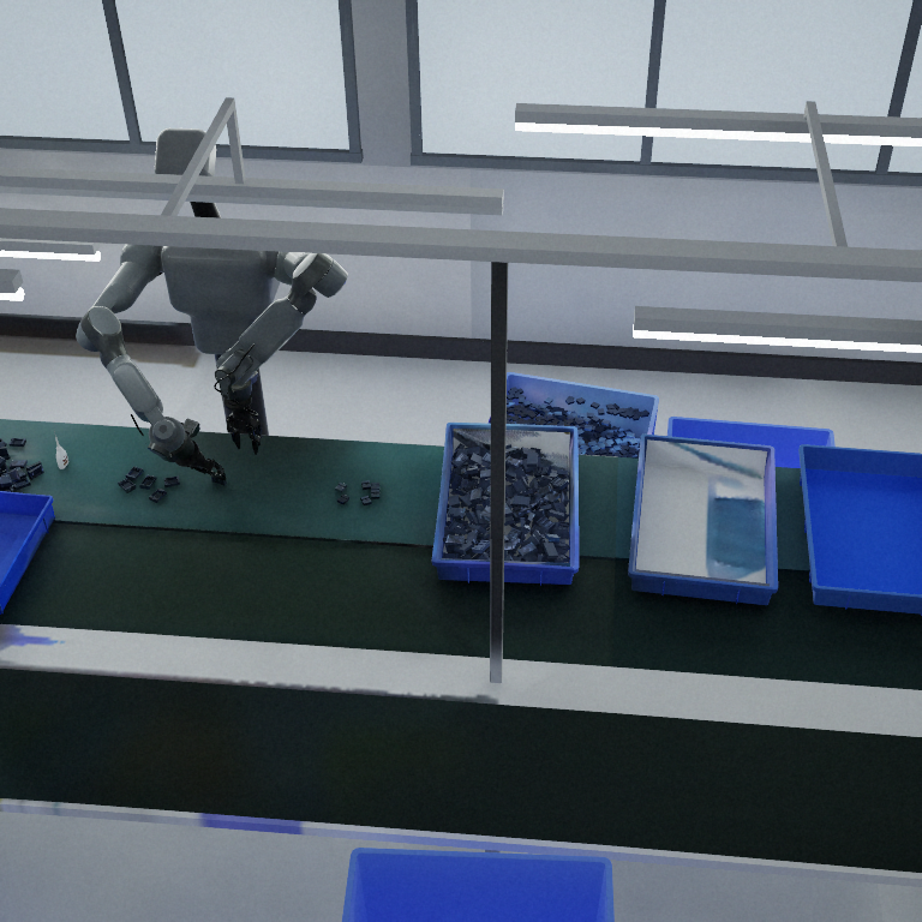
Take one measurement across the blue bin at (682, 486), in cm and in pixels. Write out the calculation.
Actual size ≈ 38.5 cm
Edges: (633, 513), (776, 526)
Size in the image = sqrt((776 - 633)^2 + (526 - 513)^2) = 144 px
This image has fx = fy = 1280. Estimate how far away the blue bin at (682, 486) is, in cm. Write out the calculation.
Depth = focal length * actual size / size in the image = 1280 * 38.5 / 144 = 342.2 cm
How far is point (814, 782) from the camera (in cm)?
295.4
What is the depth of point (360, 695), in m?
3.159
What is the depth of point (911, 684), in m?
3.177
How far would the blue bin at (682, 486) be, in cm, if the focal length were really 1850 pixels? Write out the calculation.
Depth = focal length * actual size / size in the image = 1850 * 38.5 / 144 = 494.6 cm
